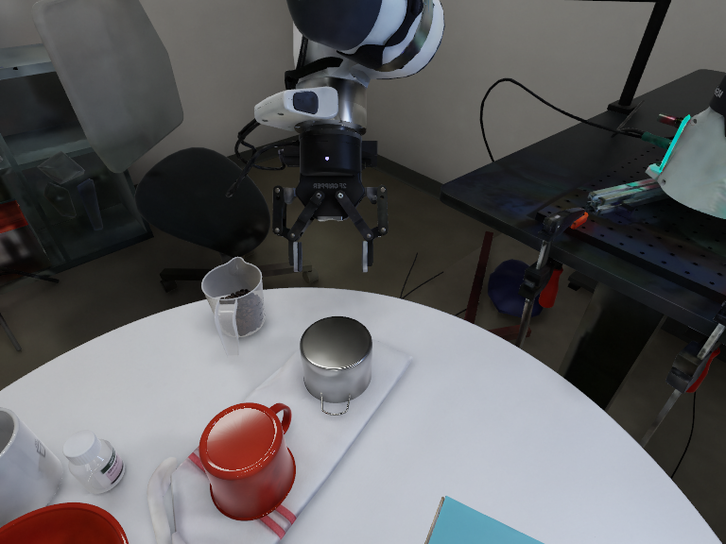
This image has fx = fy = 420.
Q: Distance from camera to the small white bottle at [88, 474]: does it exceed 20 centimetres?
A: Yes
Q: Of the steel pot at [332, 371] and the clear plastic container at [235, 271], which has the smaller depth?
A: The steel pot
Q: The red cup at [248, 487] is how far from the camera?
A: 39.4 centimetres
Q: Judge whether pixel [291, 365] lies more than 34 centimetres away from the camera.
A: Yes
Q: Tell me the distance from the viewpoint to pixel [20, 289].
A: 182.1 centimetres
